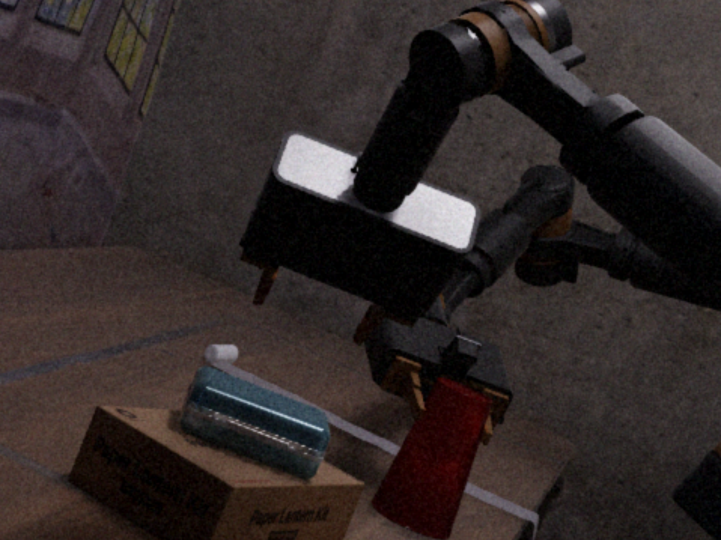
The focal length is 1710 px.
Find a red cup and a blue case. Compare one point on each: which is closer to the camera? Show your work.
Red cup: at (425, 473), depth: about 158.7 cm
Blue case: at (223, 424), depth: about 133.8 cm
Compare the depths: 133.8 < 158.7
Closer: blue case
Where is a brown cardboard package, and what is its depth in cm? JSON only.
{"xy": [232, 521], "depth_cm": 127.0}
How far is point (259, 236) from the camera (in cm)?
117.2
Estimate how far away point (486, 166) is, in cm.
252.9
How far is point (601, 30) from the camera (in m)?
2.497
